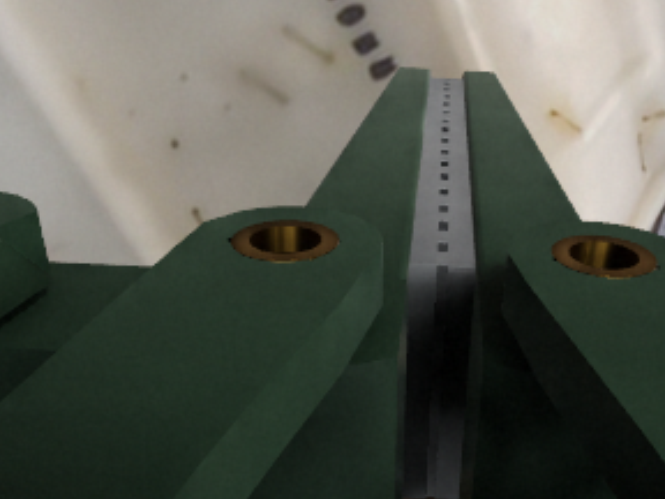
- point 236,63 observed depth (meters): 0.141
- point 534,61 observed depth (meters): 0.145
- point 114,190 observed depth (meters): 0.148
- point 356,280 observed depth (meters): 0.041
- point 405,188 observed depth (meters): 0.068
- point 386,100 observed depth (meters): 0.098
